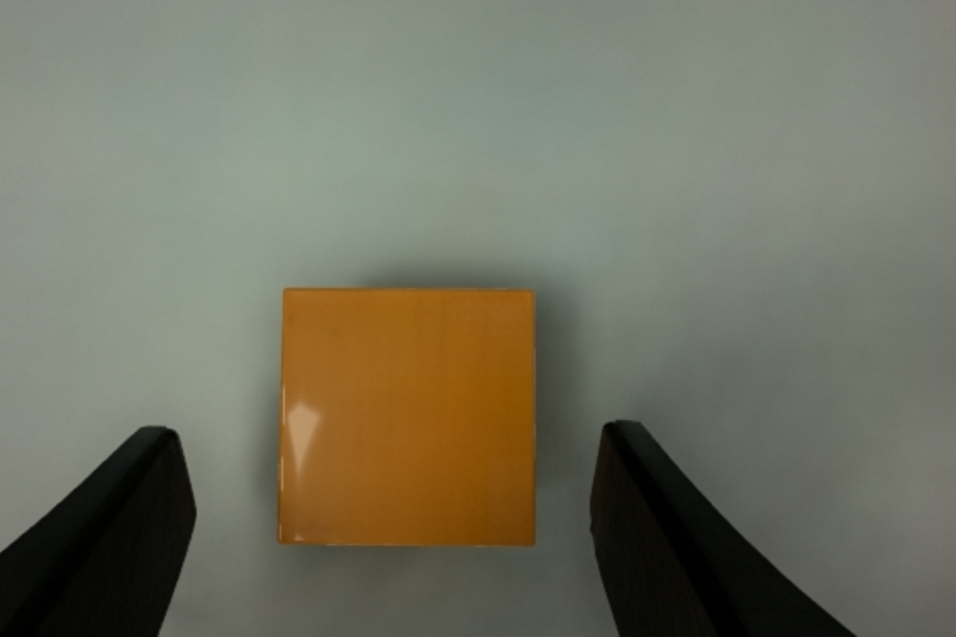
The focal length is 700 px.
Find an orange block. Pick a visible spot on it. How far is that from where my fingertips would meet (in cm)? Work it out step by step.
Where the fingertips would meet: pixel (392, 466), depth ≈ 11.6 cm
Orange block: pixel (453, 383), depth ≈ 10.8 cm
Ahead = object depth - fingertip depth = 10.8 - 11.6 = -0.8 cm
Right of the fingertips ≈ 1.0 cm
Down from the fingertips ≈ -1.5 cm
Straight-line distance = √(ahead² + right² + down²) = √((-0.8)² + 1.0² + (-1.5)²) = 2.0 cm
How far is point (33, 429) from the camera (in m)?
0.147
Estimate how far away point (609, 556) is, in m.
0.108
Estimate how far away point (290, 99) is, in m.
0.152
